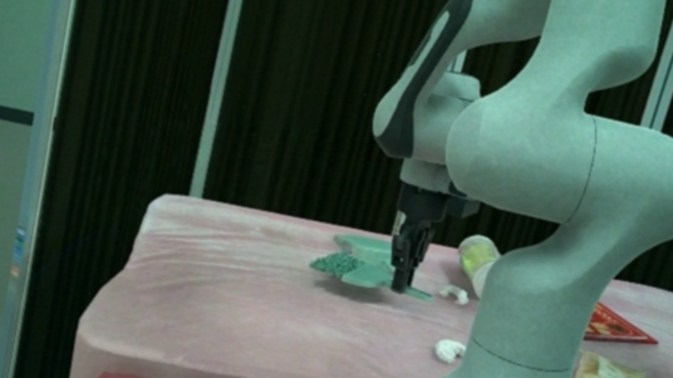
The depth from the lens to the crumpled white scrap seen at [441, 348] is 4.3 feet.
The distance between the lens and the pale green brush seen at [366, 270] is 4.9 feet.
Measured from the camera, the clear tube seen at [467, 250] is 5.6 feet away.
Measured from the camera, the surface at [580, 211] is 2.9 feet away.
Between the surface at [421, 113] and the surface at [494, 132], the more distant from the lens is the surface at [421, 113].
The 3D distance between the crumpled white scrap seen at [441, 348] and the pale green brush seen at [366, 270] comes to 0.8 feet.
